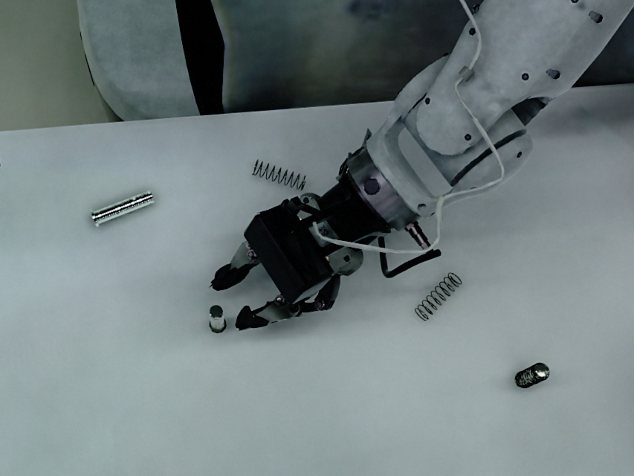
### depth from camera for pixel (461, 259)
873 millimetres

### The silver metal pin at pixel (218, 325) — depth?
809 millimetres

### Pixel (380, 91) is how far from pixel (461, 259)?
200 millimetres

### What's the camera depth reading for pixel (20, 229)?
849 millimetres

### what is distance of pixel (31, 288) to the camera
834 millimetres

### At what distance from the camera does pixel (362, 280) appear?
859 millimetres

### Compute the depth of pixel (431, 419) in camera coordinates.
827 millimetres

